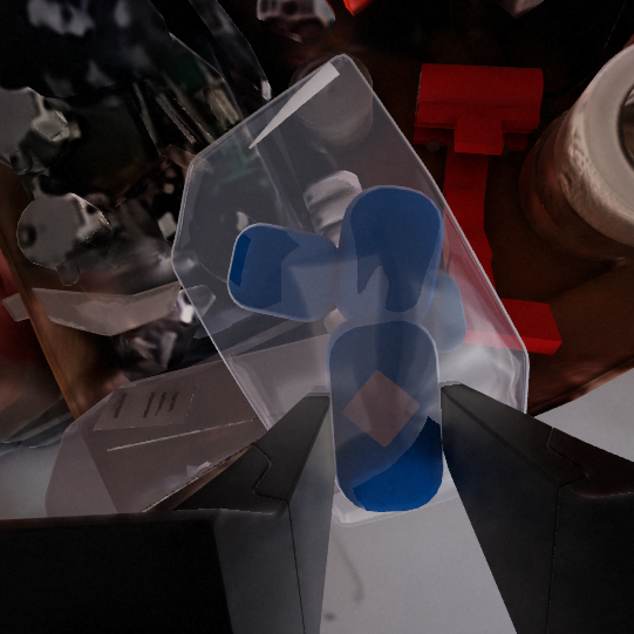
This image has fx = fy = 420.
With respect to the gripper tips, the lateral displacement of the red plastic bracket seen at (469,110) is six centimetres to the right.
The range from the camera to the red plastic bracket seen at (469,110) is twenty centimetres.
